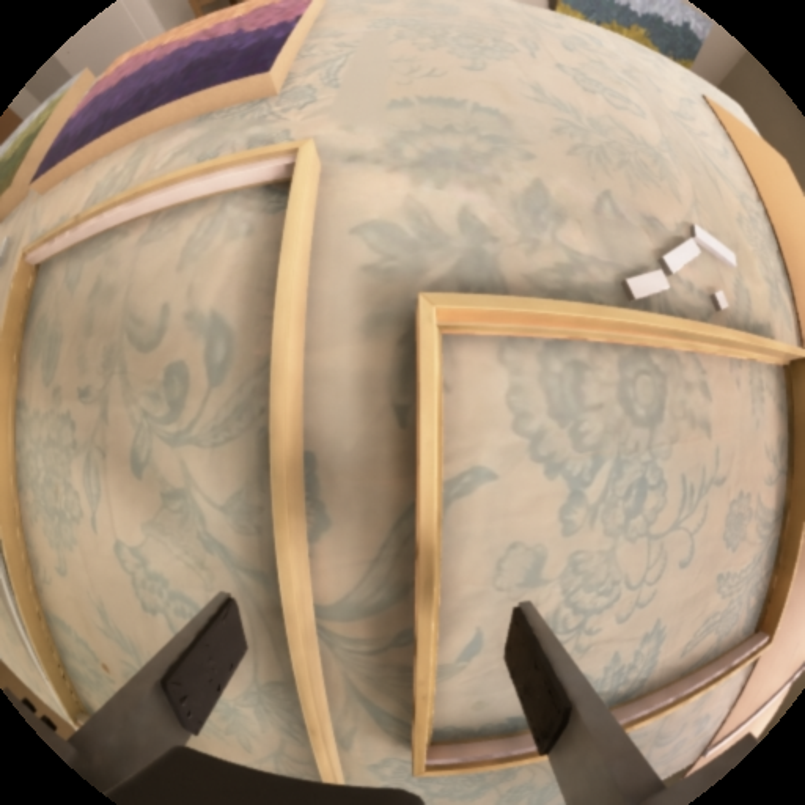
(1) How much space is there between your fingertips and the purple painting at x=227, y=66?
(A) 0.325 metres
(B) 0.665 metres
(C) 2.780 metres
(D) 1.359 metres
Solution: (A) 0.325 metres
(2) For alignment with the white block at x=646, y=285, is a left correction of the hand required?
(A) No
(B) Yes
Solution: (A) No
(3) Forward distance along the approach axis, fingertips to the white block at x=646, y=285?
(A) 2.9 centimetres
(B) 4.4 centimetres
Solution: (B) 4.4 centimetres
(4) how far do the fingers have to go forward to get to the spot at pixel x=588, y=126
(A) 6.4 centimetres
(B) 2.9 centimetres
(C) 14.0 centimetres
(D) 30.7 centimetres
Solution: (A) 6.4 centimetres
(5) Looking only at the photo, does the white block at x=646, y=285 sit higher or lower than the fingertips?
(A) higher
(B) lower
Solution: (A) higher
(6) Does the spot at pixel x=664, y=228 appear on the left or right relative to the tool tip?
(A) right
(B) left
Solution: (A) right
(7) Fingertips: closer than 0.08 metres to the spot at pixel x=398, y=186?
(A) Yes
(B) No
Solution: (B) No
